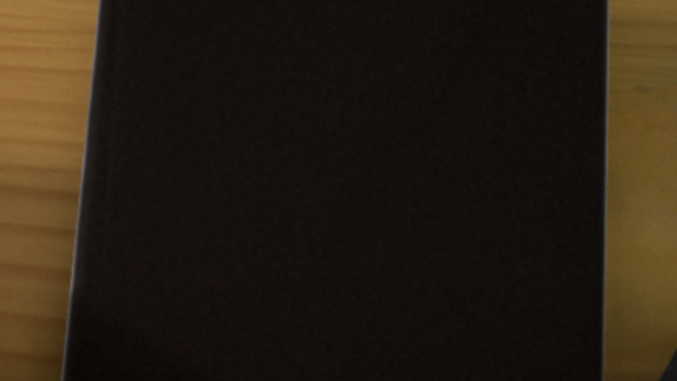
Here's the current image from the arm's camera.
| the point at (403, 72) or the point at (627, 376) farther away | The point at (627, 376) |
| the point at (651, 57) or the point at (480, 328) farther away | The point at (651, 57) |
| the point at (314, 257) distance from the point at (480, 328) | 2.6 cm |
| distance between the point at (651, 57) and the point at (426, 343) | 10.4 cm |
